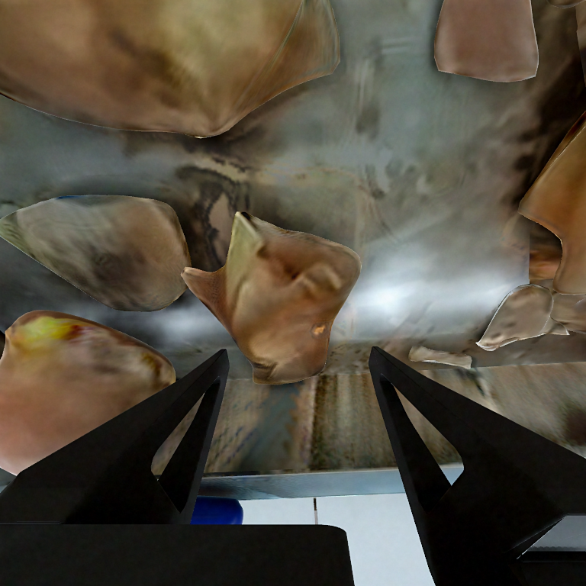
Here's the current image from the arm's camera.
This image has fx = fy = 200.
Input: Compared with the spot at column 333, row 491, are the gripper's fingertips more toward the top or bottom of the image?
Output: top
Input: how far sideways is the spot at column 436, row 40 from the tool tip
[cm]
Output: right 4.9
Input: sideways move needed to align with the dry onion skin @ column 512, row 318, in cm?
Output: right 14.3
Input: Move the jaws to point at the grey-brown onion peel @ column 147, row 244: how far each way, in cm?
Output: left 7.5 and up 6.2
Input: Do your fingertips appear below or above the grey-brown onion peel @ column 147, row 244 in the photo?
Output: below
